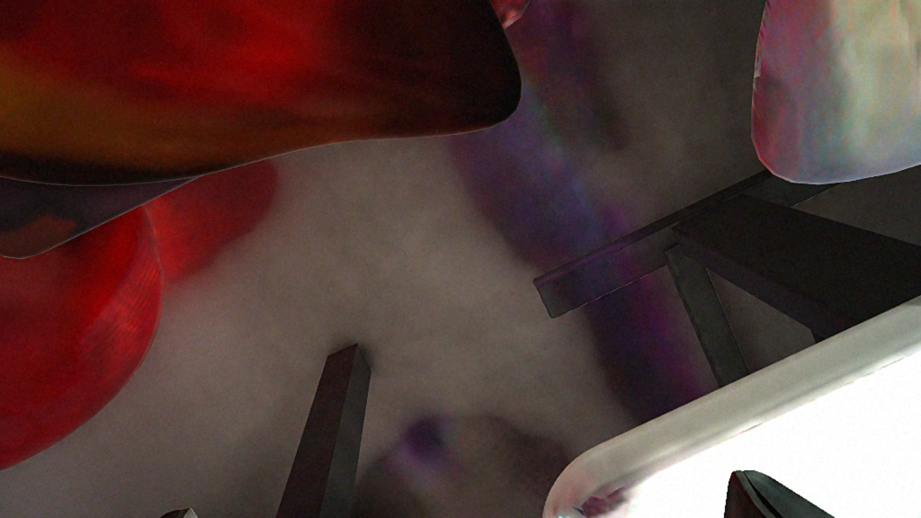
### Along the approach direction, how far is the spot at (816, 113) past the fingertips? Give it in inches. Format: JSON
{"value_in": 8.0}

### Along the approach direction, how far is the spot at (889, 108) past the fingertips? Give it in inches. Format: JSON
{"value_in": 7.8}

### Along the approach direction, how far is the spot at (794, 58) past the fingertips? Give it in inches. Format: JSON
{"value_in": 8.1}

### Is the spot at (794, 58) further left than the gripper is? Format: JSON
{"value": false}

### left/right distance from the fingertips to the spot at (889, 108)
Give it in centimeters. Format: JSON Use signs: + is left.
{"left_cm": -15.7}

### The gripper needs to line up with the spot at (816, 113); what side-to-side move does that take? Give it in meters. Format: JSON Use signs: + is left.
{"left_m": -0.135}

